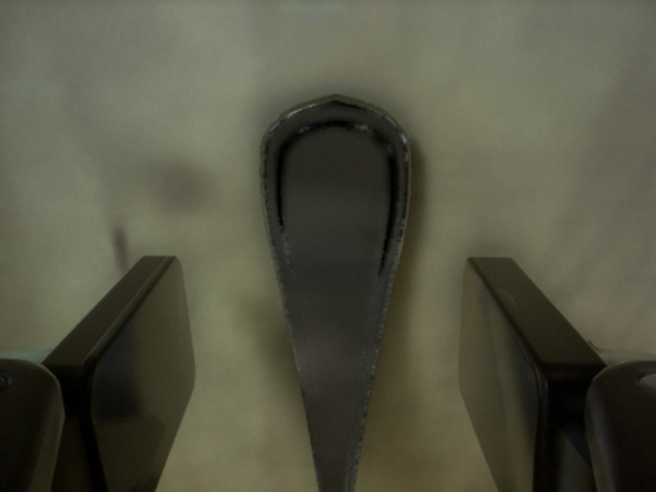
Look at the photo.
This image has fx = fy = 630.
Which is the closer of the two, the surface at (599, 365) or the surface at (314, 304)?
The surface at (599, 365)
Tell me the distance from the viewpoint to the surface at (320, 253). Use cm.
9.8 cm
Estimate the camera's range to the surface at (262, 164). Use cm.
8.9 cm
